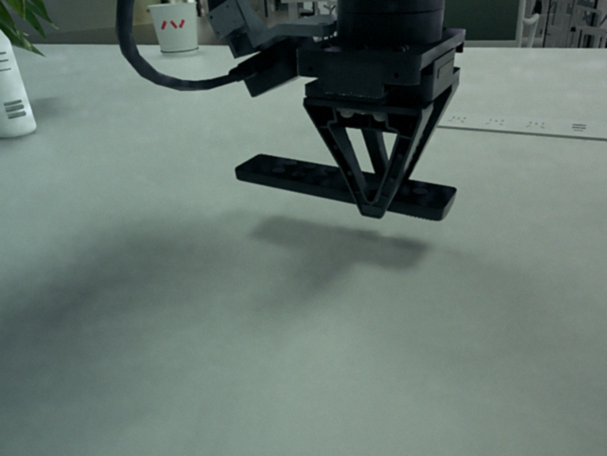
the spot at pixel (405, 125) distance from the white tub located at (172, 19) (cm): 105.6
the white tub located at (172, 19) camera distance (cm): 115.8
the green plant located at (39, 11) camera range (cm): 77.8
